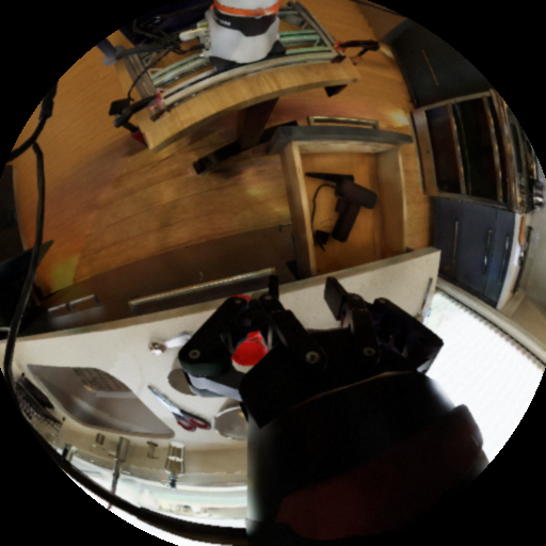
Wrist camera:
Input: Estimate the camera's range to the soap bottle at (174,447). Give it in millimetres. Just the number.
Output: 449
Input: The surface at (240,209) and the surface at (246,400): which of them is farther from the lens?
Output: surface at (240,209)
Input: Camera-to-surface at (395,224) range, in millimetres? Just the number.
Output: 425
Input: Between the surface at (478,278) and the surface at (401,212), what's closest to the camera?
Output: surface at (401,212)
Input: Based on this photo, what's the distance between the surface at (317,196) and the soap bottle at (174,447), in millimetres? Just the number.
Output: 913
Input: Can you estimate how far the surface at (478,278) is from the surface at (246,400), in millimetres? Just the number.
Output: 1763
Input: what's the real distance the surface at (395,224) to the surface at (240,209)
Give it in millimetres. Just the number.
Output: 895
